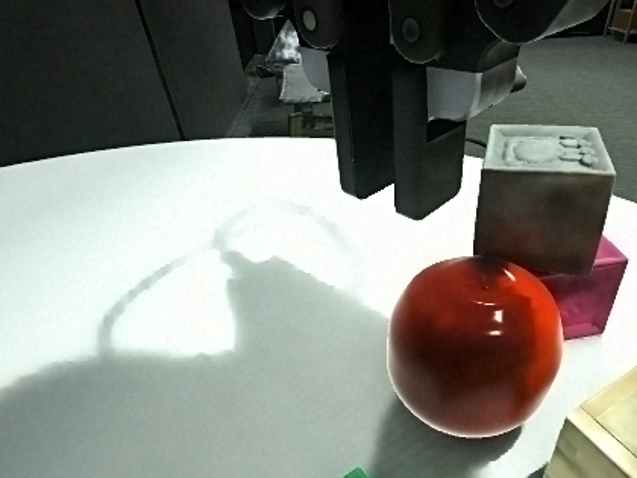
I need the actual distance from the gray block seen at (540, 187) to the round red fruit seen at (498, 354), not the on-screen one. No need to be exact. Roughly 3in.
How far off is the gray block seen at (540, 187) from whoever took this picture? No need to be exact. 7in from the camera.
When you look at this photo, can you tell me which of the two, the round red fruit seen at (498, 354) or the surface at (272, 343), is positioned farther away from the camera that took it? the surface at (272, 343)
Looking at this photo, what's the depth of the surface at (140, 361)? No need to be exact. That's 10in.
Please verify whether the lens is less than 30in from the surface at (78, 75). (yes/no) No
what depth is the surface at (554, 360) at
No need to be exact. That's 6in.
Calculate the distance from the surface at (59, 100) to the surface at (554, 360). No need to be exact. 52in
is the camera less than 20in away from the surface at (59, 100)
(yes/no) No
